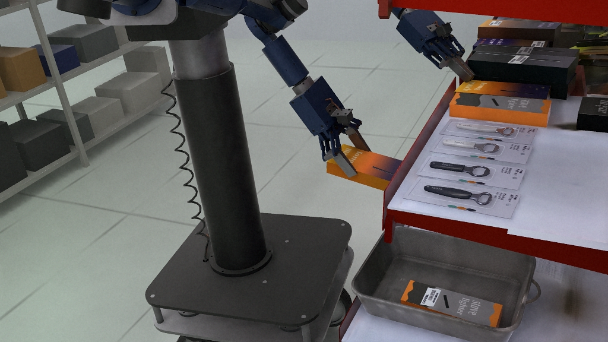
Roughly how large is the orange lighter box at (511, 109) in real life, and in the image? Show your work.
Real span ≈ 18.1 cm
Endpoints: (450, 103), (549, 114)
Span in pixels = √((549 - 450)² + (114 - 103)²) = 100 px
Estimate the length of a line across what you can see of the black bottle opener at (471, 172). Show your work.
Real span ≈ 15.9 cm
Endpoints: (421, 165), (521, 179)
Span in pixels = √((521 - 421)² + (179 - 165)²) = 101 px
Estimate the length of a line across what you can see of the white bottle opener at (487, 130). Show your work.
Real span ≈ 16.0 cm
Endpoints: (444, 126), (534, 136)
Span in pixels = √((534 - 444)² + (136 - 126)²) = 91 px
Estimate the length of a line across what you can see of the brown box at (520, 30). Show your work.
Real span ≈ 18.0 cm
Endpoints: (478, 28), (560, 32)
Span in pixels = √((560 - 478)² + (32 - 28)²) = 82 px
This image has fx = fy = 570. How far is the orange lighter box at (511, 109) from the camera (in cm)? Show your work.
Distance from the camera = focal length · real span / span in pixels = 570 · 18.1 / 100 = 103.2 cm
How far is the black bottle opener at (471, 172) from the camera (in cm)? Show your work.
Distance from the camera = focal length · real span / span in pixels = 570 · 15.9 / 101 = 89.7 cm
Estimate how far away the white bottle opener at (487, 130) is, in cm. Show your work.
Distance from the camera = focal length · real span / span in pixels = 570 · 16.0 / 91 = 100.2 cm
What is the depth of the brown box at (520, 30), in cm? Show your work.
Distance from the camera = focal length · real span / span in pixels = 570 · 18.0 / 82 = 125.1 cm
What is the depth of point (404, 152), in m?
3.025
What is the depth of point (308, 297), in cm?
153.7
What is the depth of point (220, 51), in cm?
138.9
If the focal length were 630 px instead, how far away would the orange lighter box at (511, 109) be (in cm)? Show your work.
Distance from the camera = focal length · real span / span in pixels = 630 · 18.1 / 100 = 114.0 cm
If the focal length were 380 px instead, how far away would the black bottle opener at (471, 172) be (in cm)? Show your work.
Distance from the camera = focal length · real span / span in pixels = 380 · 15.9 / 101 = 59.8 cm
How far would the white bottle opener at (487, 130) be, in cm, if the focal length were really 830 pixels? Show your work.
Distance from the camera = focal length · real span / span in pixels = 830 · 16.0 / 91 = 145.9 cm
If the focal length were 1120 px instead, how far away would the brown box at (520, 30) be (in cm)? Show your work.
Distance from the camera = focal length · real span / span in pixels = 1120 · 18.0 / 82 = 245.9 cm
